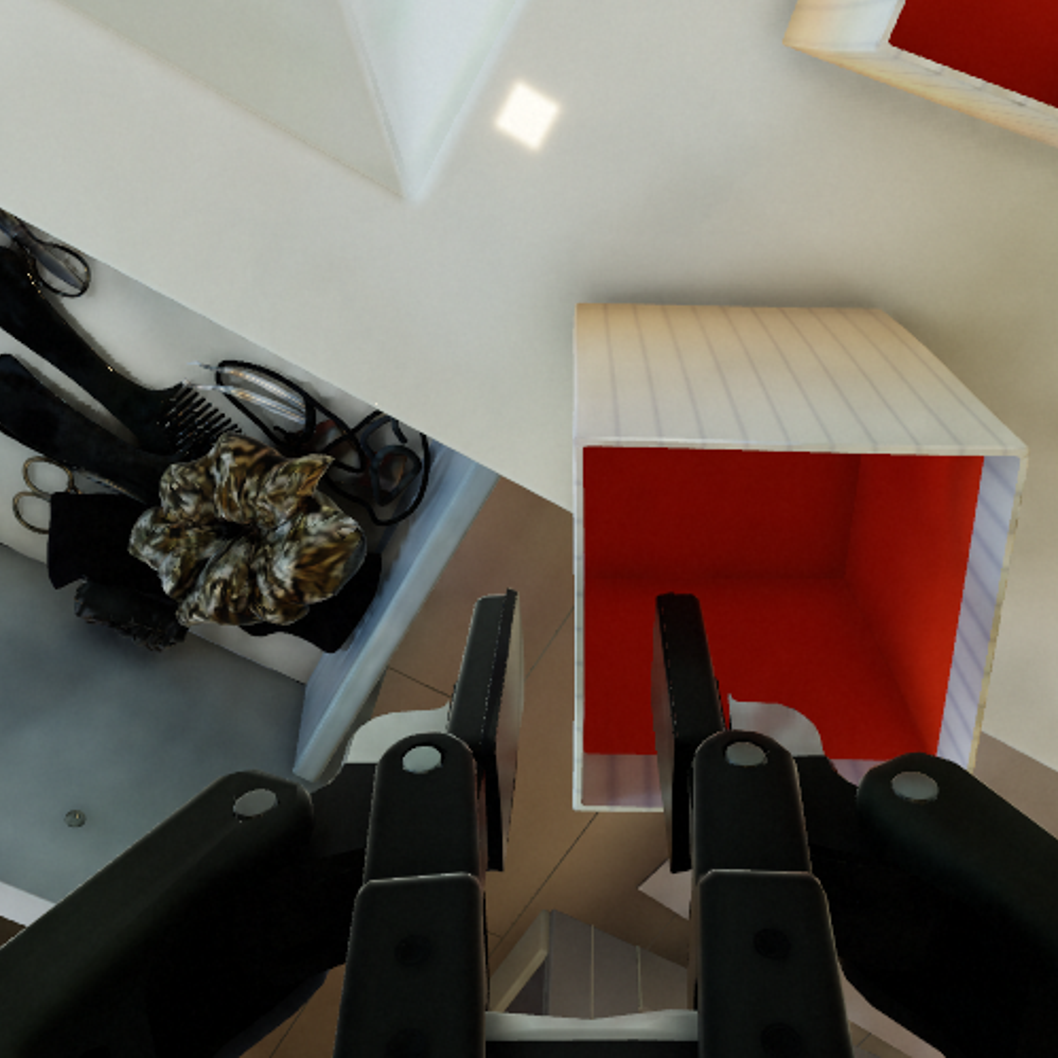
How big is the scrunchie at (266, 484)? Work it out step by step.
True span ≈ 9.4 cm
Edge pixels: (203, 458), (300, 618)
Span in the image = sqrt((300 - 203)^2 + (618 - 458)^2) = 187 px
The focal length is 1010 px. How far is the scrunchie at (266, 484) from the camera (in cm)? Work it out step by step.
Depth = focal length * true span / span in the image = 1010 * 9.4 / 187 = 50.8 cm
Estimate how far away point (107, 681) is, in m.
0.52
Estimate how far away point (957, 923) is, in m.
0.12
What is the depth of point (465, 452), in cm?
25.2
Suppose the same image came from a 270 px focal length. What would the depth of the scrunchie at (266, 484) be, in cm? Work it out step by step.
Depth = focal length * true span / span in the image = 270 * 9.4 / 187 = 13.6 cm
